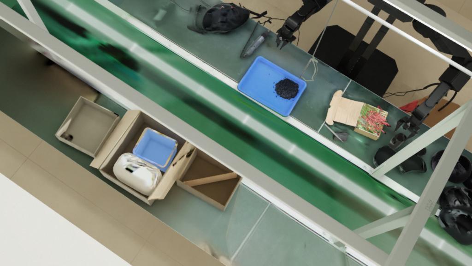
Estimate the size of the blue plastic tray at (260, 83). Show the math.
Physical size ≈ 33.4 cm
Edge pixels: (247, 71), (297, 101)
Apparent size = sqrt((297 - 247)^2 + (101 - 71)^2) = 58 px
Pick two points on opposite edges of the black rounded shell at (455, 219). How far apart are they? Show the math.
Physical size ≈ 16.6 cm
Edge pixels: (455, 208), (455, 239)
Apparent size = 239 - 208 = 31 px
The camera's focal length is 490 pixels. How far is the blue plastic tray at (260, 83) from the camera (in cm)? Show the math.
Distance from the camera = focal length * physical size / apparent size = 490 * 33.4 / 58 = 282.2 cm
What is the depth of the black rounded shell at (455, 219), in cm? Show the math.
Distance from the camera = focal length * physical size / apparent size = 490 * 16.6 / 31 = 262.4 cm
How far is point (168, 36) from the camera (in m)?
2.870
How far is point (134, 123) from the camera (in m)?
2.544
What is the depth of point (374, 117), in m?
2.715
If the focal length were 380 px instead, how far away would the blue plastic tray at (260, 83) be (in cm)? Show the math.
Distance from the camera = focal length * physical size / apparent size = 380 * 33.4 / 58 = 218.8 cm
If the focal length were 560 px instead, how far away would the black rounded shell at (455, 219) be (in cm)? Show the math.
Distance from the camera = focal length * physical size / apparent size = 560 * 16.6 / 31 = 299.9 cm
